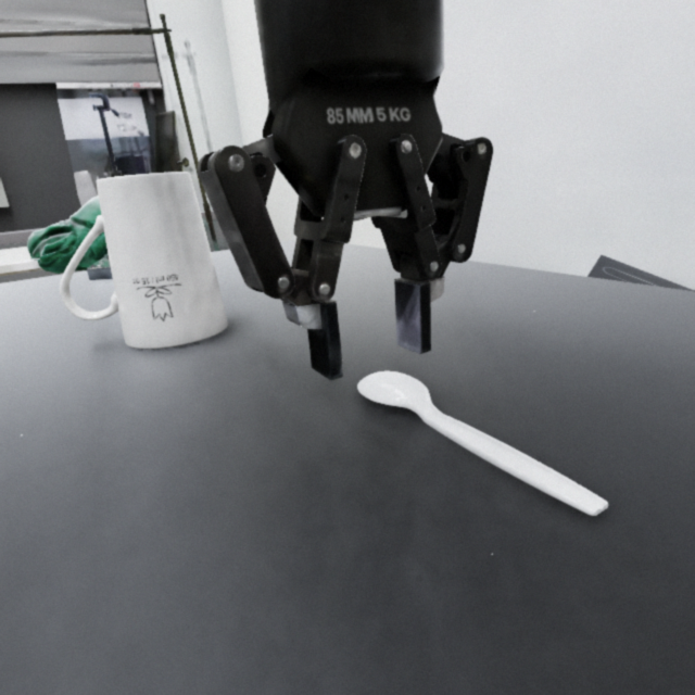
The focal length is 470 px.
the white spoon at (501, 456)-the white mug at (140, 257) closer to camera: the white spoon
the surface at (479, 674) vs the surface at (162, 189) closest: the surface at (479, 674)
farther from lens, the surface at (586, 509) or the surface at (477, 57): the surface at (477, 57)
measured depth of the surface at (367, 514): 16.7 cm
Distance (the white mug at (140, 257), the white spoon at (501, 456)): 28.9 cm
